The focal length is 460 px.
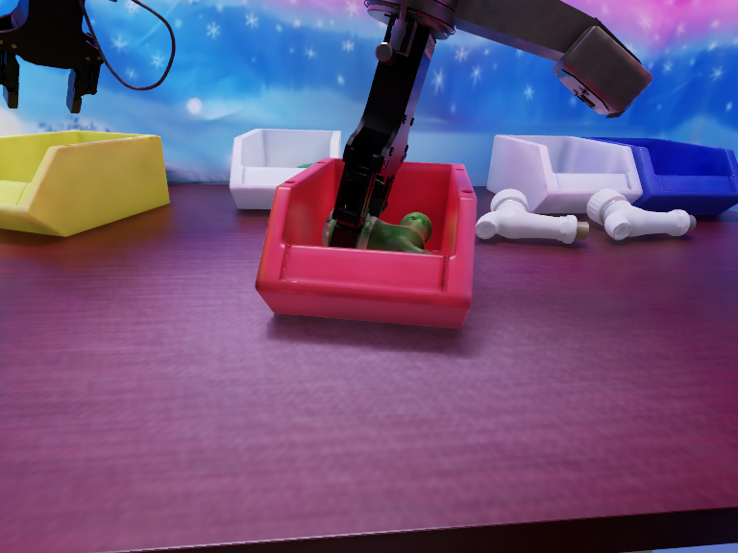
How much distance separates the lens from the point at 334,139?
1.778 feet

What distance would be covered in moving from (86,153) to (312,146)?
0.300 metres

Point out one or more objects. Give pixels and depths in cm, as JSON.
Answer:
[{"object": "white faucet", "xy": [513, 219], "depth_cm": 44.9}, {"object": "yellow bin", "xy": [42, 191], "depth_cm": 40.4}]

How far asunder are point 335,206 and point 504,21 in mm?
145

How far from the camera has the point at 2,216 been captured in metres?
0.414

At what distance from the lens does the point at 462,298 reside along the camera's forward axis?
0.249m

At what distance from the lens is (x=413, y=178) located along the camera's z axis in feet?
1.304

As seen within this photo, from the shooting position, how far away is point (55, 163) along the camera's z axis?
41.1 centimetres

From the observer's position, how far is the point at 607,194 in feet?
1.654

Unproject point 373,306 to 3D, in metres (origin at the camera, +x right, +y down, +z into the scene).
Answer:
(0.002, 0.018, 0.266)

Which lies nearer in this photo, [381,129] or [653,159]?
[381,129]

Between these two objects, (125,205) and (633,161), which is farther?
(633,161)

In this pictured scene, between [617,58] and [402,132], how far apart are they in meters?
0.128

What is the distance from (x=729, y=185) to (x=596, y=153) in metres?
0.155

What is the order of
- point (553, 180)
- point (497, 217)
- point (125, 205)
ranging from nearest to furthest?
point (497, 217) → point (125, 205) → point (553, 180)

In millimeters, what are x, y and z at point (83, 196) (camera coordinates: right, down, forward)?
(-276, -78, 444)

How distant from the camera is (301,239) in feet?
1.020

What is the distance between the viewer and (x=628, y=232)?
0.459 meters
